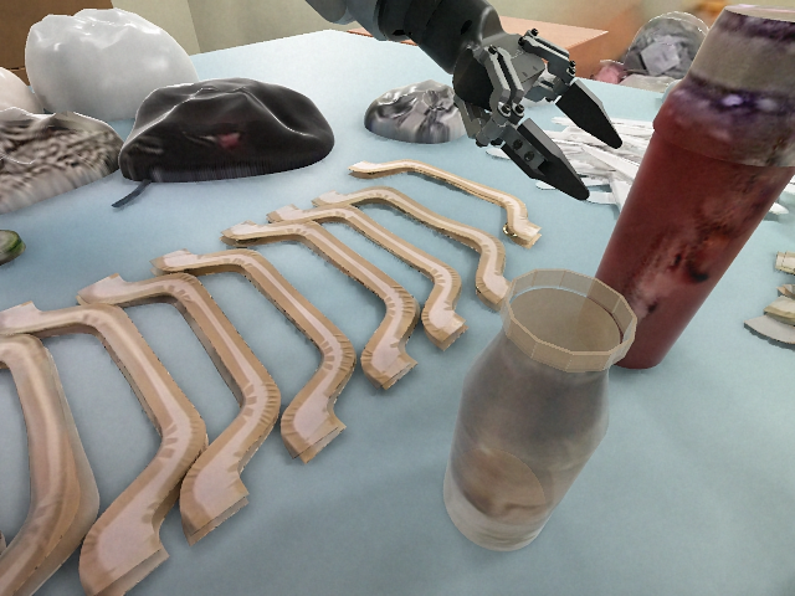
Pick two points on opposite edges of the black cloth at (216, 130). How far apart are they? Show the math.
Physical size ≈ 29.0 cm
Edges: (120, 151), (318, 109)
Apparent size = √((318 - 120)² + (151 - 109)²) = 202 px
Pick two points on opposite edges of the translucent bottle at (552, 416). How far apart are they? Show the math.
Physical size ≈ 6.0 cm
Edges: (462, 390), (605, 432)
Apparent size = √((605 - 462)² + (432 - 390)²) = 149 px
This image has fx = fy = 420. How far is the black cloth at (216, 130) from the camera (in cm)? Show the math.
Depth = focal length × physical size / apparent size = 420 × 29.0 / 202 = 60.3 cm
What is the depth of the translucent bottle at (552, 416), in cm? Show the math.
Depth = focal length × physical size / apparent size = 420 × 6.0 / 149 = 16.9 cm
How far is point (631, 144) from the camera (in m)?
0.584
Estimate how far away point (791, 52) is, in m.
0.195
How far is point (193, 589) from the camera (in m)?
0.223
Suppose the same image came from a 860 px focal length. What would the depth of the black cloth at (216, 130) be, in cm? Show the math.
Depth = focal length × physical size / apparent size = 860 × 29.0 / 202 = 123.5 cm
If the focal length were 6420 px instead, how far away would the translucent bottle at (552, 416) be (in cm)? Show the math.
Depth = focal length × physical size / apparent size = 6420 × 6.0 / 149 = 258.5 cm
